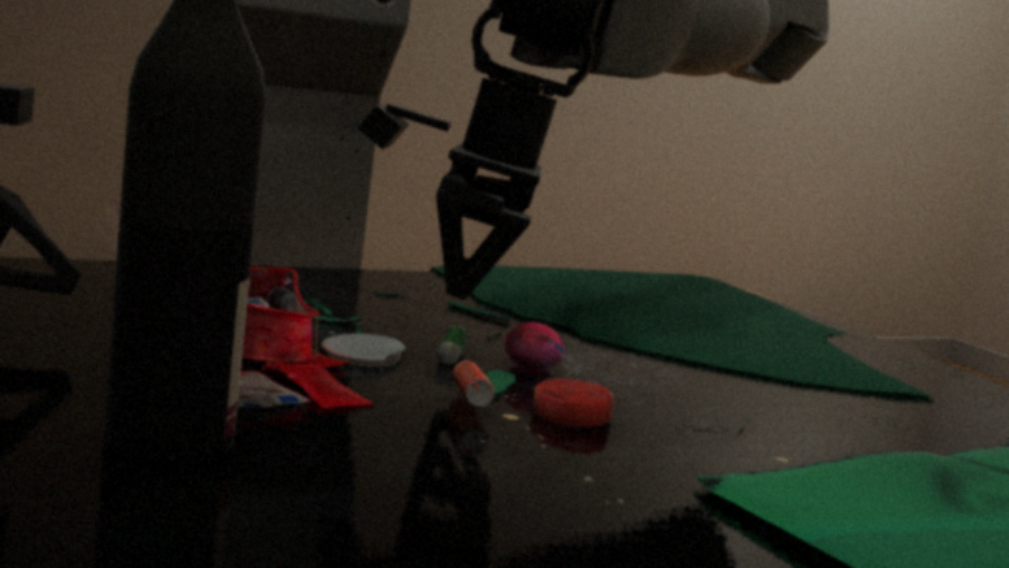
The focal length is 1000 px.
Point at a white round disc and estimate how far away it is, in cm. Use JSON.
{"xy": [352, 346], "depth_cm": 73.9}
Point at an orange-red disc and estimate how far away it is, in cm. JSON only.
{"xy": [578, 404], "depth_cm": 64.2}
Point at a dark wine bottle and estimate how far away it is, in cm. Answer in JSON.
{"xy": [175, 168], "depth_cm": 48.6}
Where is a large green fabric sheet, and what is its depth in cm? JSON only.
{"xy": [754, 331], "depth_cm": 94.6}
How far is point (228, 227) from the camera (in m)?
0.501
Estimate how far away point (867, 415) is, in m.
0.746
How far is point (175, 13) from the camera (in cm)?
49.3
